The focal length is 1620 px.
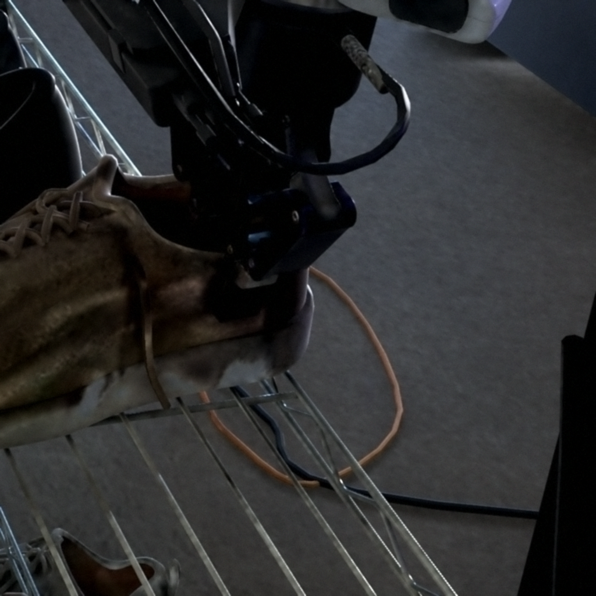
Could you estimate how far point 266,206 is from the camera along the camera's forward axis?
72.1 centimetres

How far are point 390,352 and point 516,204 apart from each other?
1.744 ft

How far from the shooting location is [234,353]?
31.08 inches

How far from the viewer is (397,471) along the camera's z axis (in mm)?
1788

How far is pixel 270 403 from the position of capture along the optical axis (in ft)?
6.14

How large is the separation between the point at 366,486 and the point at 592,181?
6.184 feet

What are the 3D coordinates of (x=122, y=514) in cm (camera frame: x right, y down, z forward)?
(-17.9, 22.1, 165.2)

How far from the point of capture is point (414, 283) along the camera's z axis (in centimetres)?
218.1

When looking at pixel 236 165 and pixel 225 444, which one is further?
pixel 225 444

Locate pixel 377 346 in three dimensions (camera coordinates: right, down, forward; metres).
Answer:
(0.098, 0.060, 2.006)

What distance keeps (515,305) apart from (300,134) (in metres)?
1.51

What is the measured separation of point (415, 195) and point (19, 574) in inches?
47.74

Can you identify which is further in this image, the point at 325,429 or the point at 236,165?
the point at 325,429

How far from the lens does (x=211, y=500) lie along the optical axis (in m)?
1.69

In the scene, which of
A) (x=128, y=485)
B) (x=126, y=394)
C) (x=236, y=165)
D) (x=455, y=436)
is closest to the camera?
(x=236, y=165)

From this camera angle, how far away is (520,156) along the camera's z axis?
8.568 ft

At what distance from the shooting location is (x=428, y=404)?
1918 mm

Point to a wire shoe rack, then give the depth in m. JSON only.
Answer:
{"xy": [313, 411], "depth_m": 0.797}
